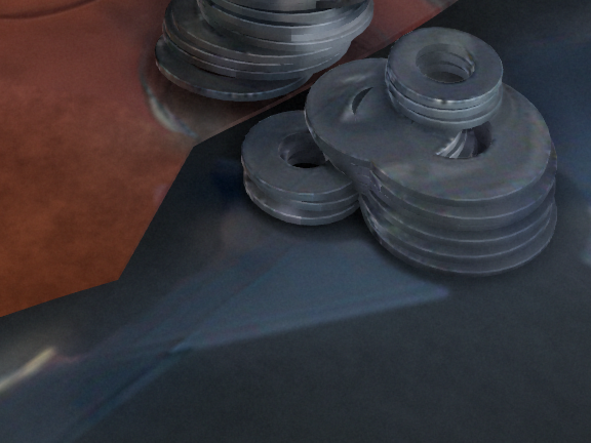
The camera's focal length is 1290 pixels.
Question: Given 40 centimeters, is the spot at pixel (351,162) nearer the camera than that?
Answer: yes

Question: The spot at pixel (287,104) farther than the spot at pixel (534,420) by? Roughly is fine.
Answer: about 6 centimeters

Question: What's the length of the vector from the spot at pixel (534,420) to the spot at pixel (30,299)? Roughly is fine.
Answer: about 9 centimeters

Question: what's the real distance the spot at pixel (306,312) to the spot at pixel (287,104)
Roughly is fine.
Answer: about 6 centimeters

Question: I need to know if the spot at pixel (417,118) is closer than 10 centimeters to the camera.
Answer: no

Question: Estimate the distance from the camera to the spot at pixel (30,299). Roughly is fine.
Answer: about 23 centimeters

